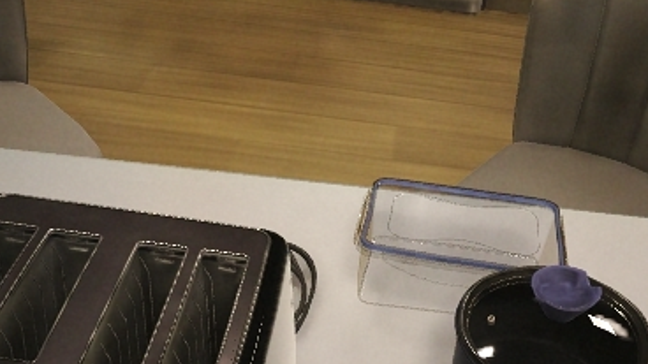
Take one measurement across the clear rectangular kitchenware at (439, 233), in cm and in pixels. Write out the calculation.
True size ~ 20.4 cm
Edge pixels: (357, 222), (566, 251)
Size in pixels = sqrt((566 - 357)**2 + (251 - 222)**2) = 211 px
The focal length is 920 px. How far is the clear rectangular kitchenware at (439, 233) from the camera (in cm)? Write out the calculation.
Depth = focal length * true size / size in pixels = 920 * 20.4 / 211 = 88.9 cm
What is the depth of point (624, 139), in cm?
174.6
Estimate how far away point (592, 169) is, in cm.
171.0
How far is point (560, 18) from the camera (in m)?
1.655
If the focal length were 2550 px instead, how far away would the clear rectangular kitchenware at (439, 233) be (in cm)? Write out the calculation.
Depth = focal length * true size / size in pixels = 2550 * 20.4 / 211 = 246.5 cm
